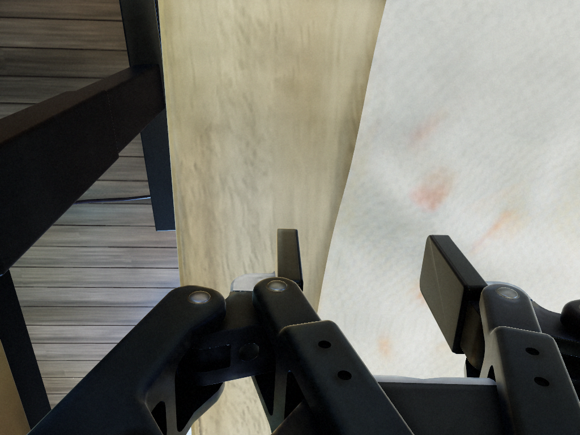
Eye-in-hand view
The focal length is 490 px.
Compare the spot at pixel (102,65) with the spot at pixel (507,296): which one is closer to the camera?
the spot at pixel (507,296)

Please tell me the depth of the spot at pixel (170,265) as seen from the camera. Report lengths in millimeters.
1239 millimetres

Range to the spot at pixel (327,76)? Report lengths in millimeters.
201 millimetres

